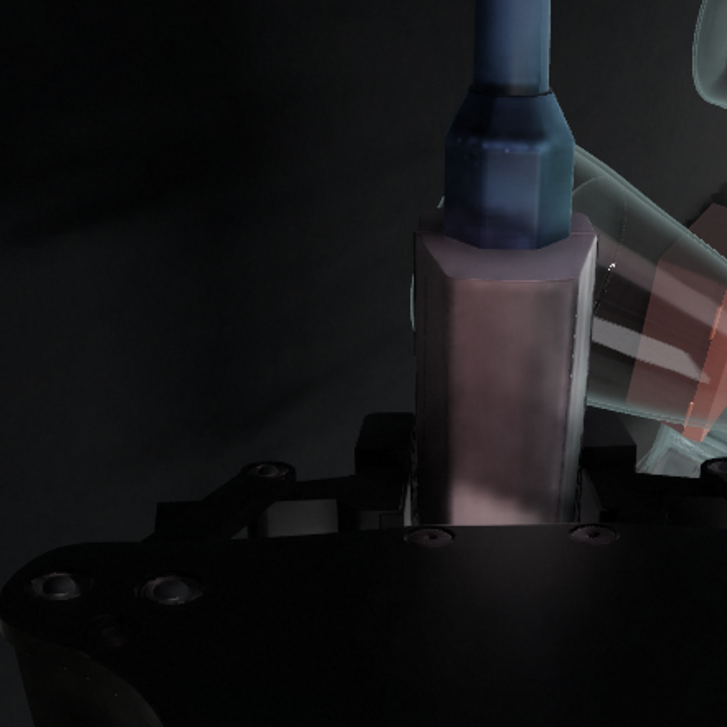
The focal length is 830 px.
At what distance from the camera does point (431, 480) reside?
0.371 feet

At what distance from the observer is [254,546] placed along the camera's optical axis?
0.08 meters

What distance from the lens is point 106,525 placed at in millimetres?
198

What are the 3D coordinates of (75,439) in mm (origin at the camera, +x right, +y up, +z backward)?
(-63, -18, -177)

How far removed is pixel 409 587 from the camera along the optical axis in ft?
0.23

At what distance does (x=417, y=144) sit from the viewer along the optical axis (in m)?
0.22

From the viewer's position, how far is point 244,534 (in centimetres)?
24.6

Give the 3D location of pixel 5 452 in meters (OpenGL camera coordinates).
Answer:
(-0.074, -0.021, -0.164)

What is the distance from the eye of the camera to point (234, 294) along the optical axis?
7.63 inches

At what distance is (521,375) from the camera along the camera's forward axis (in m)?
0.10

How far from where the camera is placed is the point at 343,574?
7.4cm
